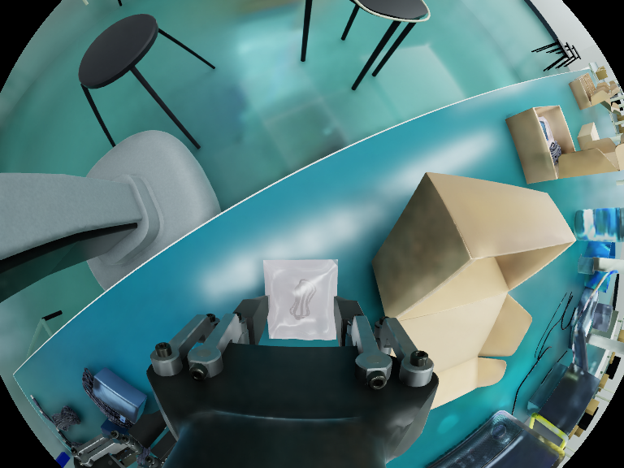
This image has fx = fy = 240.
Q: For the spot at (282, 93) and the brown cardboard box at pixel (441, 292), whose distance to the camera is larger? Use a full sentence.
A: Between the brown cardboard box at pixel (441, 292) and the spot at (282, 93), the one that lies farther from the camera is the spot at (282, 93).
Q: If I'm looking through this camera, how far away is the power adapter at pixel (122, 399)? Use a full sentence.
A: From the viewpoint of this photo, the power adapter at pixel (122, 399) is 13.5 cm away.
Q: How much distance separates the camera from the translucent plastic bag at pixel (312, 284)? Use a full sentence.
A: The translucent plastic bag at pixel (312, 284) appears at a camera distance of 15.3 cm.
Q: what is distance of the stool at pixel (133, 45) to the camera
Use a full sentence.
A: The estimated depth of the stool at pixel (133, 45) from the camera is 37.0 cm.
Q: What is the Euclidean distance between the translucent plastic bag at pixel (312, 284) and the brown cardboard box at pixel (441, 292)? Use a full sentence.
A: The Euclidean distance from the translucent plastic bag at pixel (312, 284) to the brown cardboard box at pixel (441, 292) measures 12.0 cm.
Q: Tell me the distance from the camera to the spot at (506, 205). Use a full sentence.
A: Relative to the camera, the spot at (506, 205) sits at a depth of 11.2 cm.
